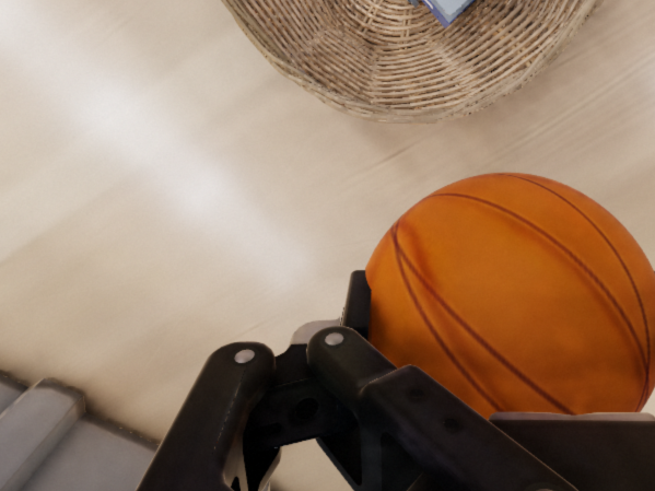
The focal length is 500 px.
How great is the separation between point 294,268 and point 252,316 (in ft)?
0.125

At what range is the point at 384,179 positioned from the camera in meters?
0.246

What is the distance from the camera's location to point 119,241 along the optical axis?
27.5cm

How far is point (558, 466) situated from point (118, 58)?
9.46 inches

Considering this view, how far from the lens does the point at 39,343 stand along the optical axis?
0.304m

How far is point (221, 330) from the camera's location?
0.948 feet

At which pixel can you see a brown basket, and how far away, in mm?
[269,26], 178 mm

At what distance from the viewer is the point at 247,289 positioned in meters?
0.277

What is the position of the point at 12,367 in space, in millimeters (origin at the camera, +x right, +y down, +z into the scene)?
(-177, 69, 312)

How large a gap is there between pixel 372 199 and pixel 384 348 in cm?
13.1

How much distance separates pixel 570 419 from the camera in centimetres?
8.8

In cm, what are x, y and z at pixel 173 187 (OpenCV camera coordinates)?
(-7.5, -2.9, 26.0)

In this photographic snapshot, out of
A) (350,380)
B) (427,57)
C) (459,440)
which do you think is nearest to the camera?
(459,440)

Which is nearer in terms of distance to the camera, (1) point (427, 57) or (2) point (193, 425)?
(2) point (193, 425)

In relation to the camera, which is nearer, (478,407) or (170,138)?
(478,407)

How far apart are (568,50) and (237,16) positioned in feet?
0.478

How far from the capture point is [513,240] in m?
0.116

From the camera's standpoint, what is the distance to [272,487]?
32.9cm
